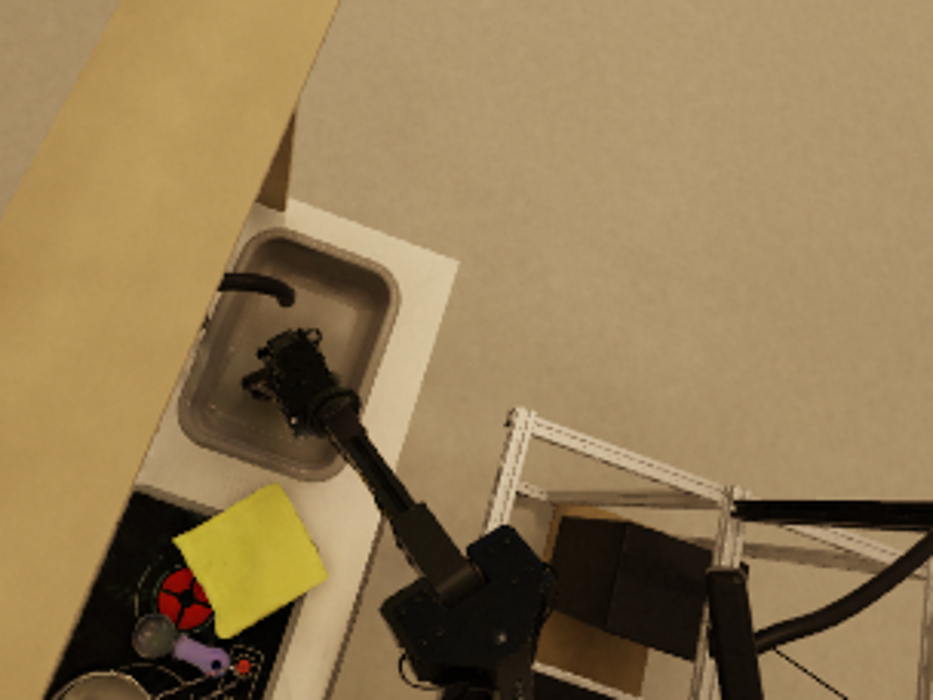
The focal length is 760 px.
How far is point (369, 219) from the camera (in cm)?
158.0
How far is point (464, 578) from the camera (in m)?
0.48
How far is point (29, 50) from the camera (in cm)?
156.5
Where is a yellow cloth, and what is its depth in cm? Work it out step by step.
Pixel: (240, 572)
Endpoints: (203, 587), (306, 528)
Span in the image = sqrt((306 - 203)^2 + (587 - 528)^2) = 119 px
True span ≈ 10.7 cm
Depth = focal length * true span / span in the image = 760 * 10.7 / 119 = 68.3 cm
